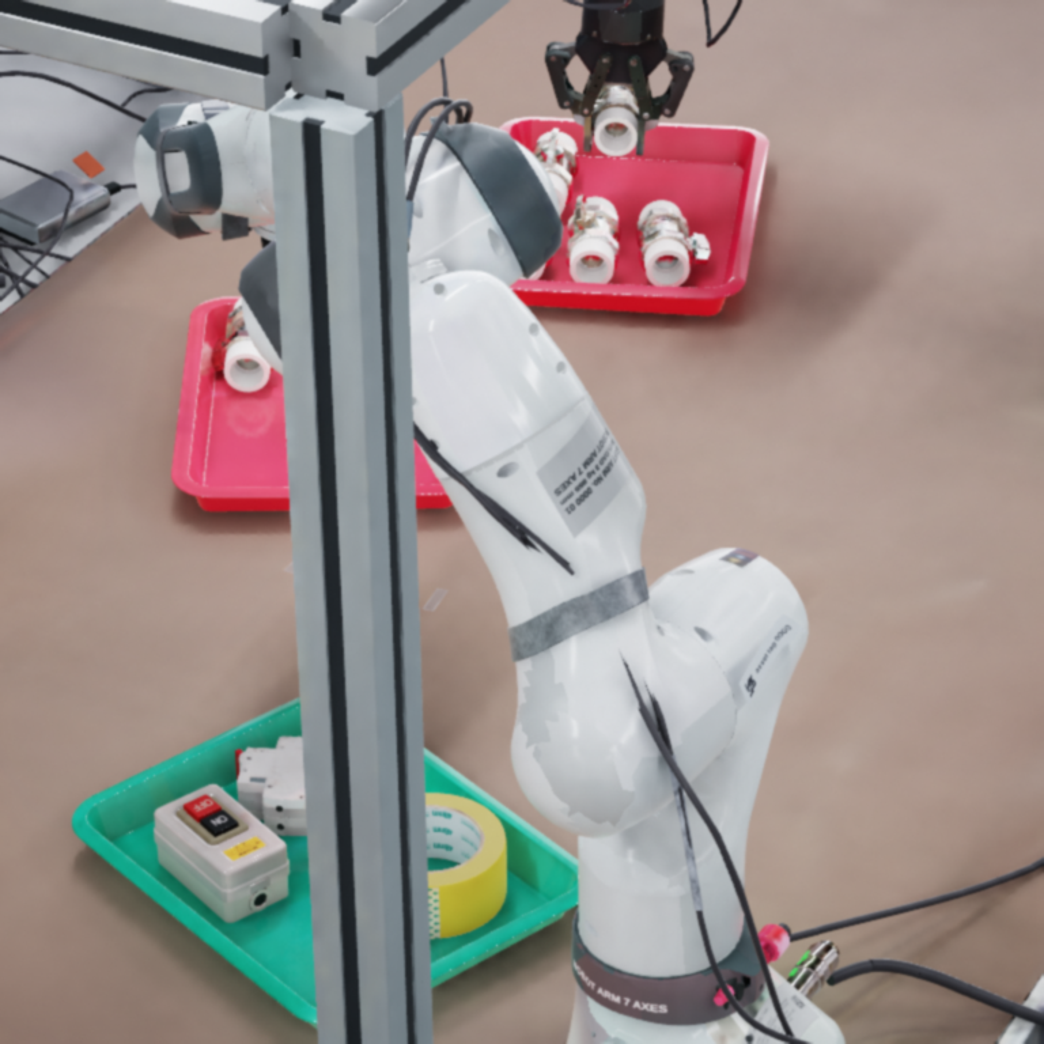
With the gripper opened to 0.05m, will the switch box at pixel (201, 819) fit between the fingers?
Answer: no
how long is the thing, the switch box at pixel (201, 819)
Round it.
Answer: It's about 0.1m long.
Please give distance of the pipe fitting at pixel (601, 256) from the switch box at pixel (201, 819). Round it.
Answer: My estimate is 0.9m.
